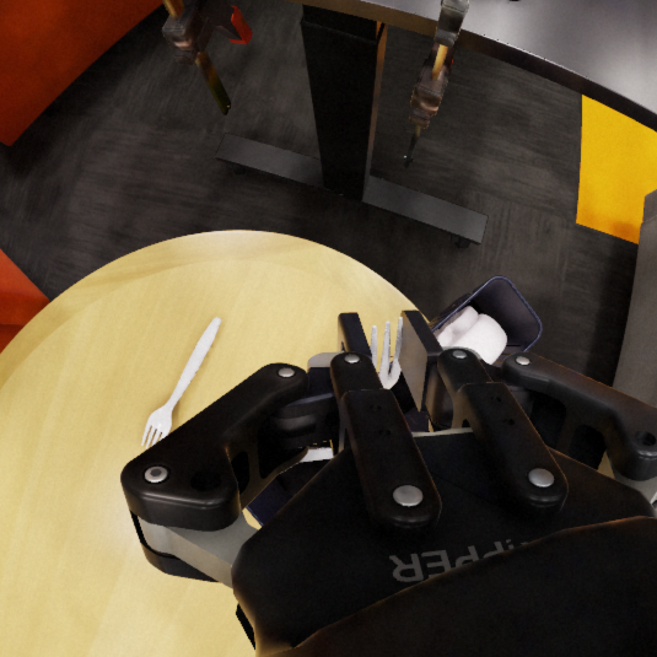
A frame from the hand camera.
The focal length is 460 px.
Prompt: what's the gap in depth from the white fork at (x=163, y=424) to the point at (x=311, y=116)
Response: 22.8 inches.

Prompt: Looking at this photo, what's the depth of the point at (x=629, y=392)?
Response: 29.3 inches.

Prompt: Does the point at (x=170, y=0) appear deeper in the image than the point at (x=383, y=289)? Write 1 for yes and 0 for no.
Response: 0

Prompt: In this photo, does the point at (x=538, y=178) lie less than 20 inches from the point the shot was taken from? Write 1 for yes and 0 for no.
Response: 0

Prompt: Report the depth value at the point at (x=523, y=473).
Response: 3.0 inches.

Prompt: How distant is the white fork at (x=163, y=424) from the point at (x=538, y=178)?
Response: 38.7 inches.

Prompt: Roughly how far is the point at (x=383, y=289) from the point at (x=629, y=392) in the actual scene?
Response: 24.6 inches.

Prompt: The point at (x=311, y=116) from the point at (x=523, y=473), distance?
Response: 42.2 inches.

